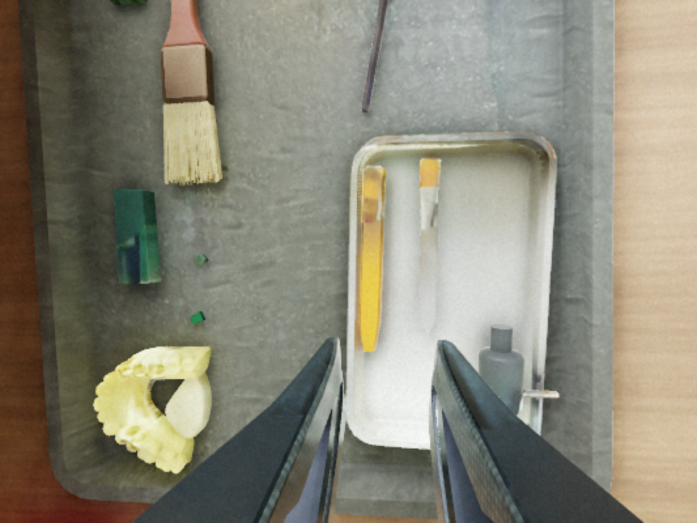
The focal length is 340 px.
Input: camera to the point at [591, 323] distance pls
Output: That's 15 cm.
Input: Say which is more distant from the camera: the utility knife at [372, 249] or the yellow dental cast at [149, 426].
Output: The yellow dental cast sits farther back.
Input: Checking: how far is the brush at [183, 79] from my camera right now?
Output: I'd say 18 cm.
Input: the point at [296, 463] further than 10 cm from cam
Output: No
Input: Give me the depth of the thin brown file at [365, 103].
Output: It's roughly 17 cm from the lens.
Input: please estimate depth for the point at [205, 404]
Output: Roughly 19 cm from the viewpoint.
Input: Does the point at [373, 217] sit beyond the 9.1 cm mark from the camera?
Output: Yes
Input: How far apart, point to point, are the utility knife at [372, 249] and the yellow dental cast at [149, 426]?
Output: Looks like 15 cm.
